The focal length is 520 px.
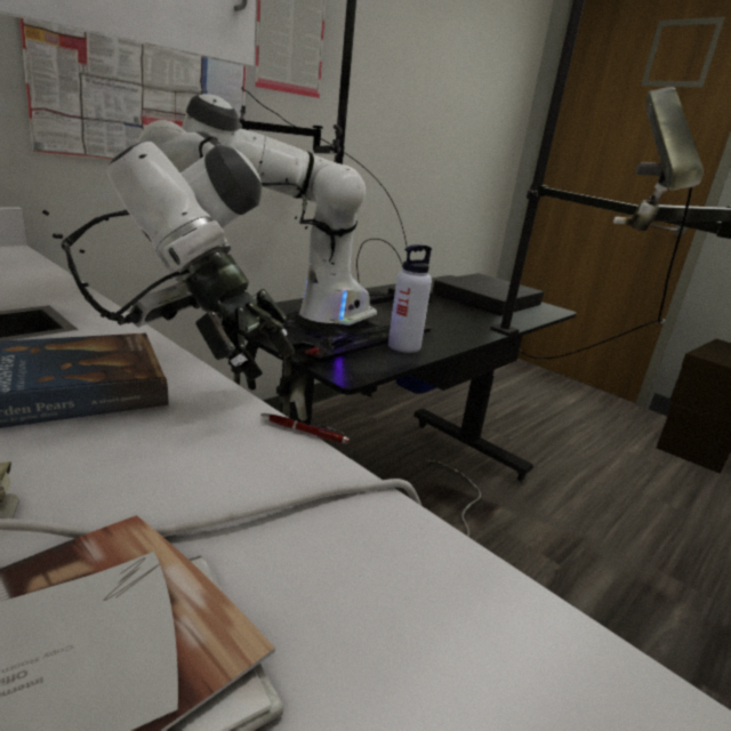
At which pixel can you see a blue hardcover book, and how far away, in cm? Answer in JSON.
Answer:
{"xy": [25, 395], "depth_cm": 66.2}

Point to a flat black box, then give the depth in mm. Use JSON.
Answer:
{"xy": [496, 289], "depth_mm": 1918}

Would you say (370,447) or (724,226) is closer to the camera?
(724,226)

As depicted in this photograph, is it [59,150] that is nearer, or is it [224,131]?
[224,131]

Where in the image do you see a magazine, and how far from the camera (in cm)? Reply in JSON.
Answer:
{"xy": [224, 648], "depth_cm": 38.8}

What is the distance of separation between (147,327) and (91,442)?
1.384 ft

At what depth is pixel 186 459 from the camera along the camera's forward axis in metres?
0.642

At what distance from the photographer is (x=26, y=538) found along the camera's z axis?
499 millimetres

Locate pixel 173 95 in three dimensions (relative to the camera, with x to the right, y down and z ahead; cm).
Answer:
(-61.6, -86.5, 167.7)

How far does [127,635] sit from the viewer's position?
1.272 feet

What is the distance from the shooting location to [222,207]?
0.765 m

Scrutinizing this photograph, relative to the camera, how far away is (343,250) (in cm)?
132.0

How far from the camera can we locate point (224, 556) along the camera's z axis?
505 mm

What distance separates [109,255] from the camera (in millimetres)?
1713

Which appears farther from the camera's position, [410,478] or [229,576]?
[410,478]

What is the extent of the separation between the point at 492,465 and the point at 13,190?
6.549ft

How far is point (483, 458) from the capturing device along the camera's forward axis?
7.732 ft

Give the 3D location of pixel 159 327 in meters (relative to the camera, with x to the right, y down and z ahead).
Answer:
(-0.759, -0.141, 1.928)

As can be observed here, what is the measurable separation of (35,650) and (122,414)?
1.286 ft

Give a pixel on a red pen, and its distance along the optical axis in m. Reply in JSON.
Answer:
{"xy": [271, 417], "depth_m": 0.737}

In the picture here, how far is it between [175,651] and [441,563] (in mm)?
260
